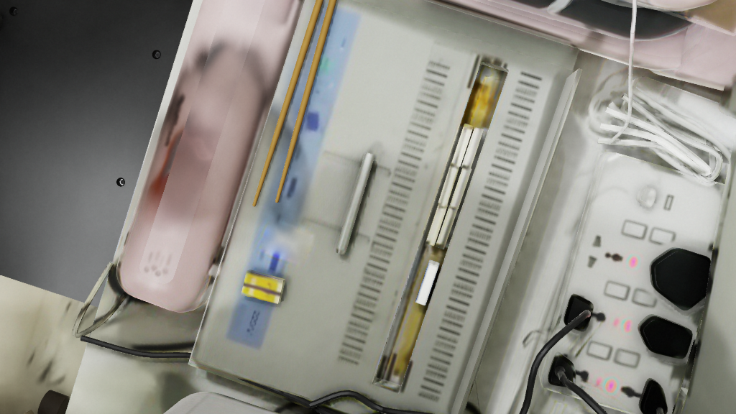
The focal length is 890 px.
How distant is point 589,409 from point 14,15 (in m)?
0.95

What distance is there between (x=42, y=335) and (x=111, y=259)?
1.425 feet

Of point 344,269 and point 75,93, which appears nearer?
point 344,269

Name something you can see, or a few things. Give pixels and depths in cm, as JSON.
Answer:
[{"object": "black adapter", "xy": [684, 279], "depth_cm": 77.1}, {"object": "coiled white cable", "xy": [705, 169], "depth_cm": 76.6}, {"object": "orange-brown chopsticks", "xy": [287, 96], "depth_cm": 78.9}]

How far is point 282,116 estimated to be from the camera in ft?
2.59

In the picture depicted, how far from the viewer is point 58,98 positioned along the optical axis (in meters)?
1.26

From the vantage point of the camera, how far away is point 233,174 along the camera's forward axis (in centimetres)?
80.1

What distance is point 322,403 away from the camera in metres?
0.79

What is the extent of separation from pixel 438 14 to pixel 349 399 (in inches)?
13.91

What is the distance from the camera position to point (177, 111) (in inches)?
31.43

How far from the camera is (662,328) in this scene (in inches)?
30.51

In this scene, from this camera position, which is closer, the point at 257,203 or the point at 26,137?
the point at 257,203

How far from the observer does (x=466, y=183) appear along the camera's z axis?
2.575 ft

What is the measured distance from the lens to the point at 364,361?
80.0cm

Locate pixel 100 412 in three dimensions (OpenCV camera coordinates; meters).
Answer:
(-0.266, 0.205, 0.883)

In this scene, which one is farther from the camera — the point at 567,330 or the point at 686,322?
the point at 686,322

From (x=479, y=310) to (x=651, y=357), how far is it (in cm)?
16.0

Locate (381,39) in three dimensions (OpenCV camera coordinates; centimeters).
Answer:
(1.2, -14.7, 78.3)
